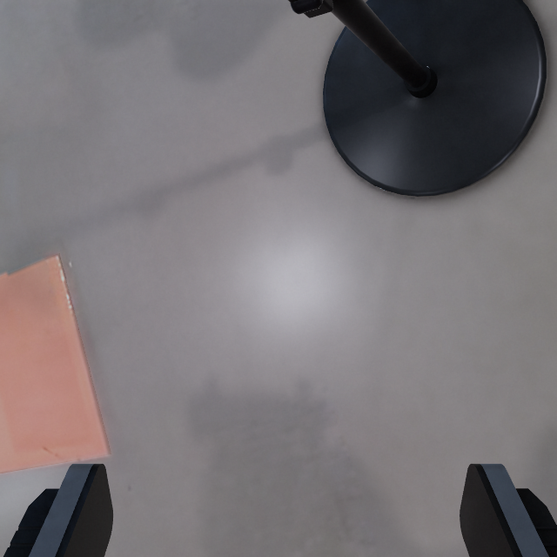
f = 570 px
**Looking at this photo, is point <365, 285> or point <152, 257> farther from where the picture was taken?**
Point <152, 257>

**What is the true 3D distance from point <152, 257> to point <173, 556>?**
~43.6 cm

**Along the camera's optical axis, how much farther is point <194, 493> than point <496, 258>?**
~20.6 cm

